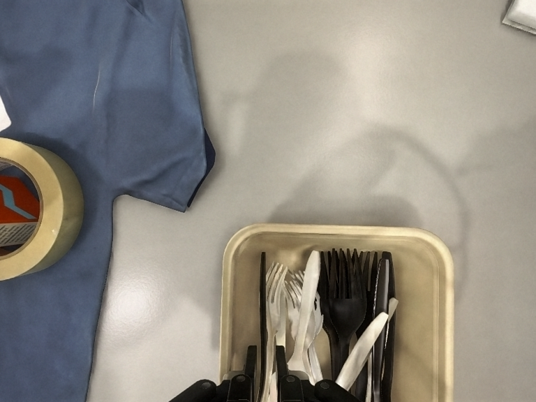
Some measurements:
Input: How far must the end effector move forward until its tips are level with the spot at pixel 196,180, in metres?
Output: About 0.011 m
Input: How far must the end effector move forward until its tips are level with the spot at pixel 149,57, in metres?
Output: About 0.026 m
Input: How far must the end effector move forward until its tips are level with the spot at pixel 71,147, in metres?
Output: About 0.028 m
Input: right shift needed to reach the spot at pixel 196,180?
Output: Nope
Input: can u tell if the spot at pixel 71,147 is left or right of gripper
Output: Left
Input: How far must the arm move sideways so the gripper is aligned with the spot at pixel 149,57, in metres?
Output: Left: 0.100 m
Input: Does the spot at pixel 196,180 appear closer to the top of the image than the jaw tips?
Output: Yep
